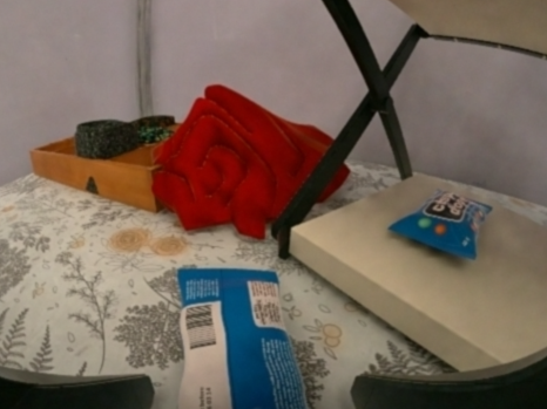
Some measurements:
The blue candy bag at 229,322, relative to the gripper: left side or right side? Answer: Looks like left.
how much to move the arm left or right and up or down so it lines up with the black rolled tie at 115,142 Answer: Move 0.169 m to the left and 0.095 m up.
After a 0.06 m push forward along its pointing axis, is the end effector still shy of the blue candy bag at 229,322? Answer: No.
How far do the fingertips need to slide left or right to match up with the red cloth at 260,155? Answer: That's 0.007 m to the right.
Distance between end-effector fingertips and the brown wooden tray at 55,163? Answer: Roughly 0.409 m.
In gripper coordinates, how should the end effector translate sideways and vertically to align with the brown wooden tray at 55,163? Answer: To center the brown wooden tray at 55,163 on the tool axis, the gripper moves 0.303 m to the left and 0.074 m up.
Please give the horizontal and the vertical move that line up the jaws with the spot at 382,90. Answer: Just 0.115 m to the right and 0.138 m up.
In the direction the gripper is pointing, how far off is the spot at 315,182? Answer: 0.146 m.
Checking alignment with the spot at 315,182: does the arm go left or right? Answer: Right.
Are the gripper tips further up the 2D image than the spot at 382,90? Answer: No.
